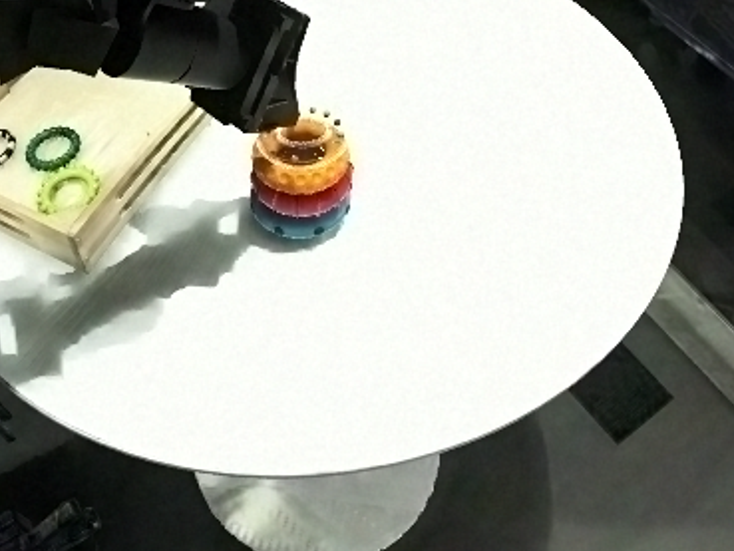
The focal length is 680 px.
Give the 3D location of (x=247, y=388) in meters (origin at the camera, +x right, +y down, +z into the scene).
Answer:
(-0.097, 0.091, 0.542)

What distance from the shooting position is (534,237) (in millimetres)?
649

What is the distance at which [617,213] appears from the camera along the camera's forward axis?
2.209ft

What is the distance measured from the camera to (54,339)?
0.558 metres

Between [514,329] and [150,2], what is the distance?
394 millimetres

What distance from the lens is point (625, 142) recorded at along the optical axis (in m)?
0.743

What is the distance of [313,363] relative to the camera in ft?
1.835

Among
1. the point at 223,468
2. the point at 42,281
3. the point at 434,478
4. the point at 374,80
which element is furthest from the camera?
the point at 434,478

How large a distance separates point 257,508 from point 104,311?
1.058m

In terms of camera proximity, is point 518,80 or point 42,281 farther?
point 518,80

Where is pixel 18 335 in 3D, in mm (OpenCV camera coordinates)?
(-312, 56, 558)

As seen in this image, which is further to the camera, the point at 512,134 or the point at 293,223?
the point at 512,134

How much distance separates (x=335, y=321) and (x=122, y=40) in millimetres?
291

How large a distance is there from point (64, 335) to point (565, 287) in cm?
45.5

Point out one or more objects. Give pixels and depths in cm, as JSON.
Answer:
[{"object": "transparent ring", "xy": [319, 150], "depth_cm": 54.8}, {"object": "blue ring", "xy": [335, 215], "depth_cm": 62.6}]

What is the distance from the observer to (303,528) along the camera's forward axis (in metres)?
1.488

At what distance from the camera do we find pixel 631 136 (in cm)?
75.1

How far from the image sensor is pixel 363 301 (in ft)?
1.960
